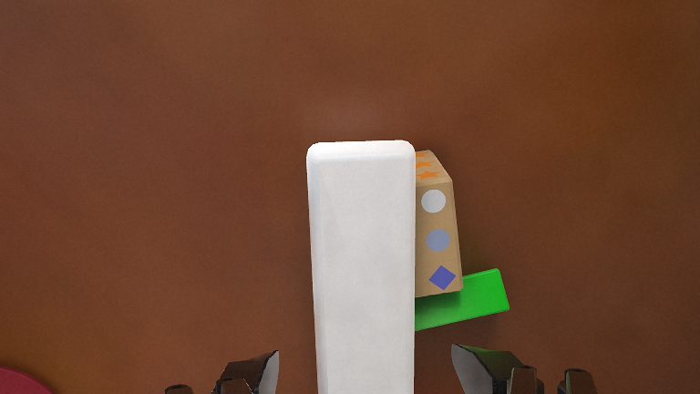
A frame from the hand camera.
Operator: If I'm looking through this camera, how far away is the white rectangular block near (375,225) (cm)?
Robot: approx. 23.0 cm
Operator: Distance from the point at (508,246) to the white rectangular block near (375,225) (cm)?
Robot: approx. 10.7 cm
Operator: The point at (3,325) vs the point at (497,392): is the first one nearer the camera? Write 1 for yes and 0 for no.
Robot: 0
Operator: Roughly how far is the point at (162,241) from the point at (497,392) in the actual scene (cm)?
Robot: approx. 19.5 cm
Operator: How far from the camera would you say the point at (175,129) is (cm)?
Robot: approx. 28.4 cm
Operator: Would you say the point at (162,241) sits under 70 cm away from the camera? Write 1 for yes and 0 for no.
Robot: 1
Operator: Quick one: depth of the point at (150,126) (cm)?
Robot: approx. 28.3 cm
